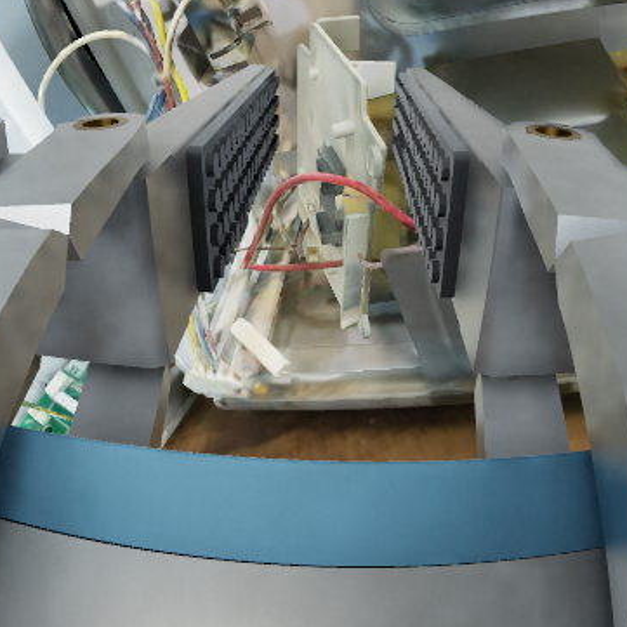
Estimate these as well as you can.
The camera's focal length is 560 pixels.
Pixel (535, 59) lies at roughly 19.5cm from the camera.
Pixel (247, 115) lies at roughly 8.7cm from the camera.
Pixel (193, 105) lies at roughly 8.2cm from the camera.
Pixel (509, 9) lies at roughly 9.9cm from the camera.
